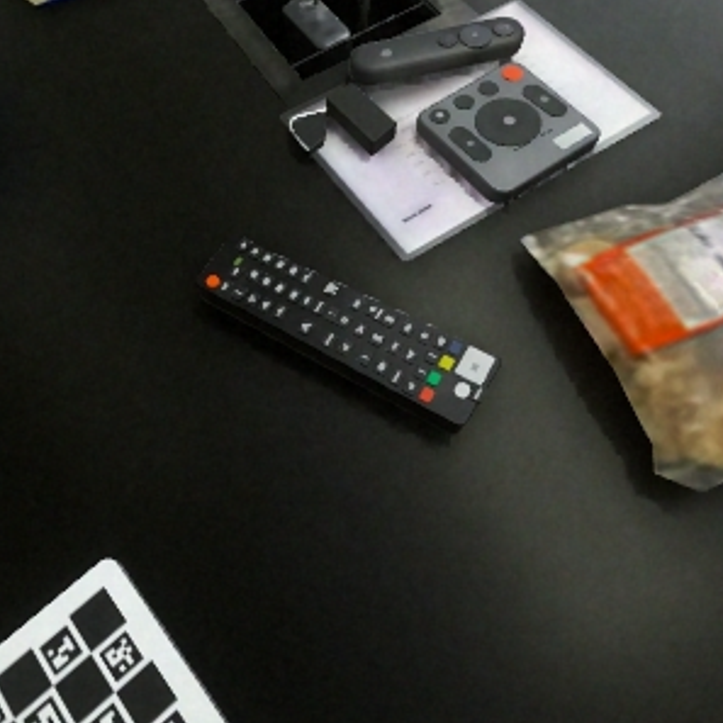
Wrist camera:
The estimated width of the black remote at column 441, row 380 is 1.7 inches.
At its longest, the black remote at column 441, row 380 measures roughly 6.3 inches.
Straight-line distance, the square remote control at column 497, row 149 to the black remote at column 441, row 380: 6.3 inches.
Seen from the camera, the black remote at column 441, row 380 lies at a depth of 10.9 inches.
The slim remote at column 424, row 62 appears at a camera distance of 14.8 inches.
